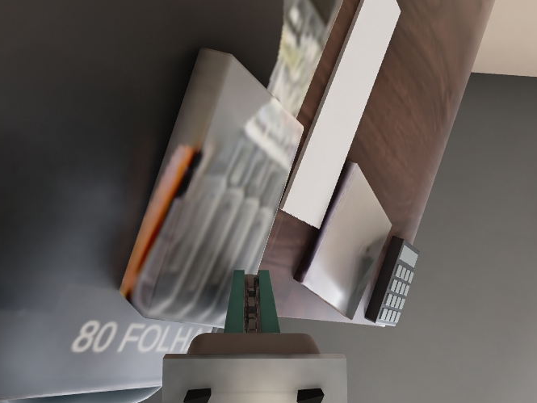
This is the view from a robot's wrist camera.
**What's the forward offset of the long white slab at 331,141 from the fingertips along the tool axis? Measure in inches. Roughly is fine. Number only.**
5

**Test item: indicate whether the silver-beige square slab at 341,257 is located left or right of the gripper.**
right

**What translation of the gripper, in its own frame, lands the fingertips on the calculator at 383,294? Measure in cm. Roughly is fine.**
13 right, then 14 down, then 20 forward

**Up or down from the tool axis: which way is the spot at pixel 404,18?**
up

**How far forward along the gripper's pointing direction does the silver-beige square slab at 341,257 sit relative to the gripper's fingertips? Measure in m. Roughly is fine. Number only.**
0.13

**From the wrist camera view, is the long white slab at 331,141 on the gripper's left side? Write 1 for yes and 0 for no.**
0

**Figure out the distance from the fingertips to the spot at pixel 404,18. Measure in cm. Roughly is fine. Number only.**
26

